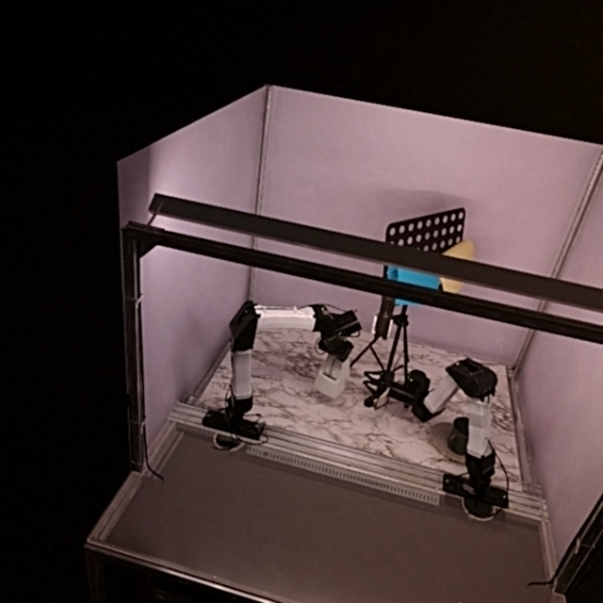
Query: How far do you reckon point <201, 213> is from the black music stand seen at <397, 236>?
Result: 0.71m
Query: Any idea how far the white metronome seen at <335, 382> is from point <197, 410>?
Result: 0.48m
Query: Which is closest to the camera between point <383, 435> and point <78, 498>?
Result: point <383, 435>
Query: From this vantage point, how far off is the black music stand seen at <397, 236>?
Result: 1.77m
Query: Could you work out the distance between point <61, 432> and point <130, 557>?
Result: 1.50m
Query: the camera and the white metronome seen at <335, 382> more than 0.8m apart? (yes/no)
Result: yes
